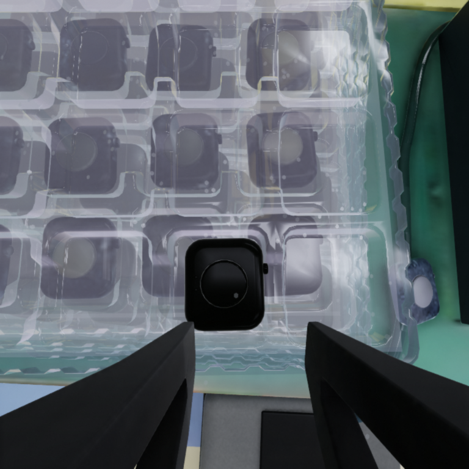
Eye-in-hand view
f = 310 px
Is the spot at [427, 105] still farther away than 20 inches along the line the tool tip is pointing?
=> No
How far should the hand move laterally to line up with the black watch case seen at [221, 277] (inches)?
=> Left: 0.4 inches
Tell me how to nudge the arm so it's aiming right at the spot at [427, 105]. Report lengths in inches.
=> Right: 6.2 inches; up: 3.2 inches
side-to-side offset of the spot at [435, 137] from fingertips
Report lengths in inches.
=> Right: 6.3 inches
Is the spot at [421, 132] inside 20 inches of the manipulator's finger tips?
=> Yes
